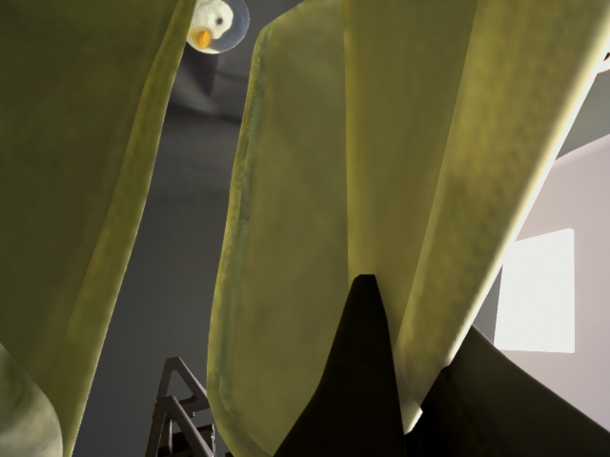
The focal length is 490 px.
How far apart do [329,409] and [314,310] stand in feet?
0.397

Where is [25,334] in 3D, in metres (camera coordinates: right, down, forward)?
(-0.075, 0.028, 0.135)

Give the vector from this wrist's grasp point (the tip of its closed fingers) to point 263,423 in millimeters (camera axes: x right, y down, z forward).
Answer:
(-25, 47, 62)

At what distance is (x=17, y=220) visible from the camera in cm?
14.9

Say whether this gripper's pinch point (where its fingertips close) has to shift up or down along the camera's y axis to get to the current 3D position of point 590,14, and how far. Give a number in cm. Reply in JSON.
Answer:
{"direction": "up", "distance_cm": 1.9}

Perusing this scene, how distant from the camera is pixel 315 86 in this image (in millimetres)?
232

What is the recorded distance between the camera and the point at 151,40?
0.697 feet

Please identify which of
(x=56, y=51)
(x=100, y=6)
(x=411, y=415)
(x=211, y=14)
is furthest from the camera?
(x=211, y=14)

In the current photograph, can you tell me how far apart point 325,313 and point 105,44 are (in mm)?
139

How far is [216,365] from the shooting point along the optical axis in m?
0.159

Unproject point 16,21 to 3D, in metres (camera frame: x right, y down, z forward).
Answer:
(-0.110, -0.079, 0.193)

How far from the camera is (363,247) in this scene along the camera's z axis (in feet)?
0.323

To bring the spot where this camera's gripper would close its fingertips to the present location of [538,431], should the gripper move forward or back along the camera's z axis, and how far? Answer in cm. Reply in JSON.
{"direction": "back", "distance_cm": 4.8}

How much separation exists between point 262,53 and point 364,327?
0.713 feet

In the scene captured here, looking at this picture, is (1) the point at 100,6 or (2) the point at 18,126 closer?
(2) the point at 18,126

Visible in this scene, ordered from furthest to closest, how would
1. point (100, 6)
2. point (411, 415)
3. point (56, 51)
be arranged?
1. point (100, 6)
2. point (56, 51)
3. point (411, 415)

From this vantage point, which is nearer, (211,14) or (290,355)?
(290,355)

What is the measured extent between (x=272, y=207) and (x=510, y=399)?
6.19 inches

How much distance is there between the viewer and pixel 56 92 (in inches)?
7.04

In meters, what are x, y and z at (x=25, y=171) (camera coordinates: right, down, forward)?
(-0.087, -0.018, 0.157)

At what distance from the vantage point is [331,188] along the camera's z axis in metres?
0.194

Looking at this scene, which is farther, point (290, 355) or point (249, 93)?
point (249, 93)

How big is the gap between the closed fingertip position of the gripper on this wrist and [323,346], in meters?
0.078

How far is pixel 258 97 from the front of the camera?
0.761 feet

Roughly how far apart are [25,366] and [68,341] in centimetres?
1.1

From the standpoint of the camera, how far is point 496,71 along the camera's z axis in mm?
21

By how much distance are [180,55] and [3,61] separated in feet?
0.217
